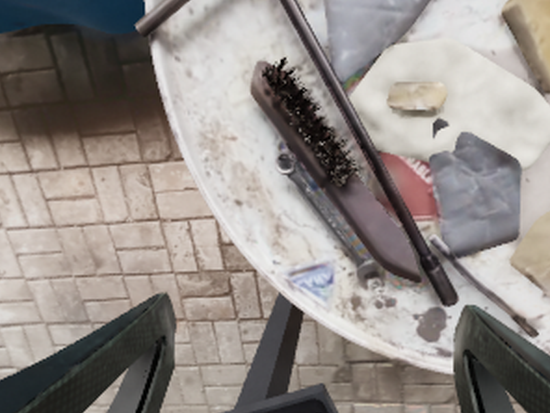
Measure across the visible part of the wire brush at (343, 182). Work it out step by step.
Actual size ≈ 20.1 cm
Edges: (259, 61), (410, 280)
Size in the image = √((410 - 259)² + (280 - 61)²) = 266 px
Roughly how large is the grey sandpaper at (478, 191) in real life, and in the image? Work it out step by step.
Actual size ≈ 9.3 cm
Edges: (471, 132), (485, 249)
Size in the image = √((485 - 471)² + (249 - 132)²) = 118 px
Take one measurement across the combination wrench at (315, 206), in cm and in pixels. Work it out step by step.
Actual size ≈ 12.8 cm
Edges: (277, 156), (369, 278)
Size in the image = √((369 - 277)² + (278 - 156)²) = 153 px
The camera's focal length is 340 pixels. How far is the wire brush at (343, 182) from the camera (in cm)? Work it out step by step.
Depth = focal length × actual size / size in the image = 340 × 20.1 / 266 = 25.7 cm
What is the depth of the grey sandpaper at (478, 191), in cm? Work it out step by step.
Depth = focal length × actual size / size in the image = 340 × 9.3 / 118 = 26.8 cm
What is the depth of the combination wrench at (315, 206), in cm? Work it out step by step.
Depth = focal length × actual size / size in the image = 340 × 12.8 / 153 = 28.4 cm
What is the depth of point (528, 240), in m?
0.267
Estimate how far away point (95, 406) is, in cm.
156.2
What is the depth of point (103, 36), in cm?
103.7
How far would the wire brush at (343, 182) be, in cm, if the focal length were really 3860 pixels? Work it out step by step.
Depth = focal length × actual size / size in the image = 3860 × 20.1 / 266 = 291.7 cm
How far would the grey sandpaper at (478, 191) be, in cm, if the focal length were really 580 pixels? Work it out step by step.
Depth = focal length × actual size / size in the image = 580 × 9.3 / 118 = 45.7 cm
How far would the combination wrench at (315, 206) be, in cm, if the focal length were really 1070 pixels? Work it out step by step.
Depth = focal length × actual size / size in the image = 1070 × 12.8 / 153 = 89.5 cm
